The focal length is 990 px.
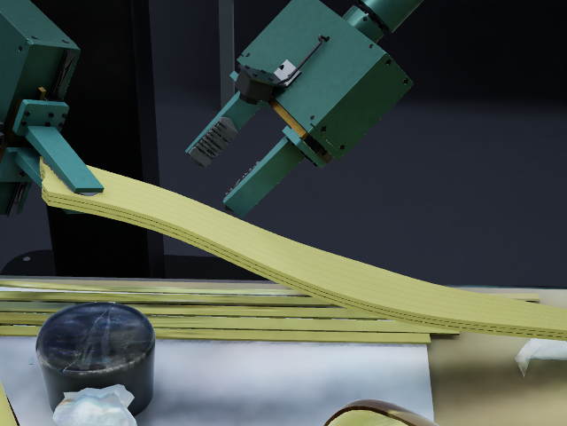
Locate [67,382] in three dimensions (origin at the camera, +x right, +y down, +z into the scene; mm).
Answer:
(-181, 142, 828)

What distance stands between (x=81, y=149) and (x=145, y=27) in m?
0.184

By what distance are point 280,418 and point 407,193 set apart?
1.871m

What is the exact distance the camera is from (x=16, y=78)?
719 mm

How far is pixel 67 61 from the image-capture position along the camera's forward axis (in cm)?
72.9

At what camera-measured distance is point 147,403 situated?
0.880 metres

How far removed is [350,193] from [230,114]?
1824 millimetres

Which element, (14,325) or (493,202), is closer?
(14,325)

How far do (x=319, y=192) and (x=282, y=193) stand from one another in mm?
102

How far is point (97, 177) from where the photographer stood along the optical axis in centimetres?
72.6

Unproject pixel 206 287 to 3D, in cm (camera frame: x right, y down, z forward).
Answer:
(-8.1, 7.9, 104.3)

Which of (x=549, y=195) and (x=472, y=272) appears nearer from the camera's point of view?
(x=472, y=272)

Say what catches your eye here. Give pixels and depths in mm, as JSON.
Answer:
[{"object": "yellow strap", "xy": [27, 297], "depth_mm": 1008}, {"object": "dark grey cylinder", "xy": [106, 390], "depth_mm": 830}]

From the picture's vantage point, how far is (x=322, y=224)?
2554 mm

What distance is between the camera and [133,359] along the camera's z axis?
0.838 meters

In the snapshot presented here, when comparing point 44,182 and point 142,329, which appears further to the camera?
point 142,329

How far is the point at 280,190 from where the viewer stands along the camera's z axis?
2.699m

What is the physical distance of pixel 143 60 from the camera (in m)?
1.320
